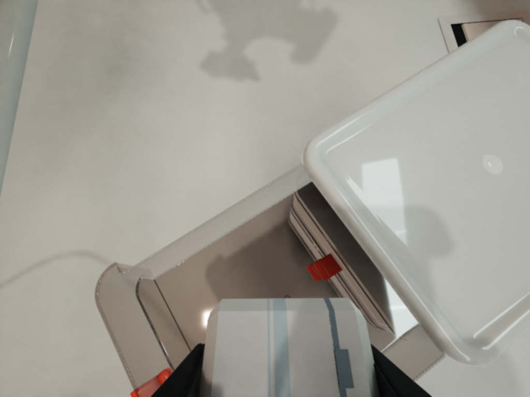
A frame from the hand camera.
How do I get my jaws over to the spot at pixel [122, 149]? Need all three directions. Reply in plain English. The fingertips need to go 0.172 meters left, 0.055 meters up and 0.250 meters forward.
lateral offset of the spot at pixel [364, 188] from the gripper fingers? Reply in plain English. That's 0.044 meters right.
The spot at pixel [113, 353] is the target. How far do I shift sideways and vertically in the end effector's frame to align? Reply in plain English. In the gripper's own frame, pointing the fingers straight at the spot at pixel [113, 353] calls for a shift of 0.151 meters left and 0.128 meters down.
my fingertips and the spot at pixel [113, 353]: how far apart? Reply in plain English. The spot at pixel [113, 353] is 0.243 meters away.
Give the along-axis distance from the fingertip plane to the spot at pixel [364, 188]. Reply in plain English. About 0.061 meters, forward only.
